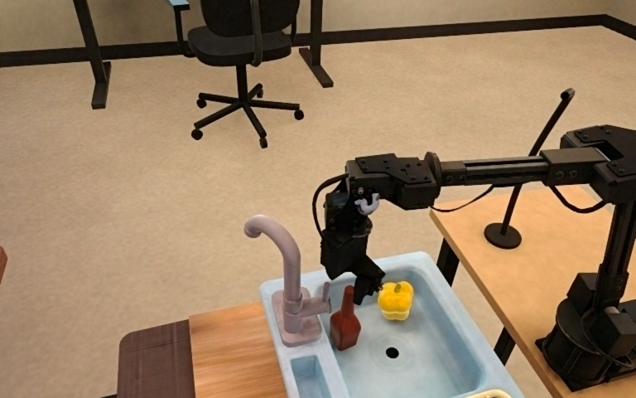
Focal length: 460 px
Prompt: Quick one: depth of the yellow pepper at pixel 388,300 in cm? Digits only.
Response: 65.3

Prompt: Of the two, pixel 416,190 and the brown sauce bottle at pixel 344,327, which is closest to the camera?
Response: pixel 416,190

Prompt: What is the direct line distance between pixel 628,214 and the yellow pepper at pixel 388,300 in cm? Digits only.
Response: 30.9

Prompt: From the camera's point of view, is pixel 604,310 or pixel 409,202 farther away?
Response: pixel 604,310

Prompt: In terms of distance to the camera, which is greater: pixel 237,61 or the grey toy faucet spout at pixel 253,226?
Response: pixel 237,61

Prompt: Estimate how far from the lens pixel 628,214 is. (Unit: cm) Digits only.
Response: 52.5

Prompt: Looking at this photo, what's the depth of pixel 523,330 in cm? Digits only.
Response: 75.5

